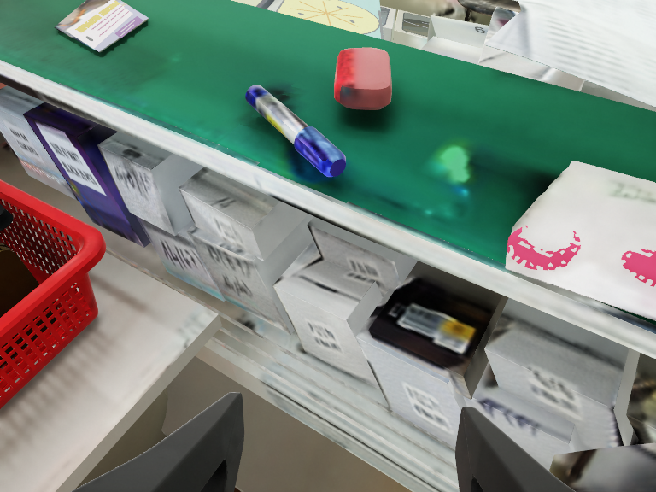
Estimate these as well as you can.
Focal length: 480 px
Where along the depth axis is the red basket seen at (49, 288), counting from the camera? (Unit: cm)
roughly 28.3 centimetres
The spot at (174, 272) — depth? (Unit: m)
roughly 0.470 metres
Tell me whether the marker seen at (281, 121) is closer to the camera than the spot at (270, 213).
yes
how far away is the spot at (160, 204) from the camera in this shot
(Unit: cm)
roughly 38.4 centimetres
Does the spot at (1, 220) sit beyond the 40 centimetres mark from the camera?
no
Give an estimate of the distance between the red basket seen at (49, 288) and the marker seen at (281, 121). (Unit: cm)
roughly 16.7 centimetres
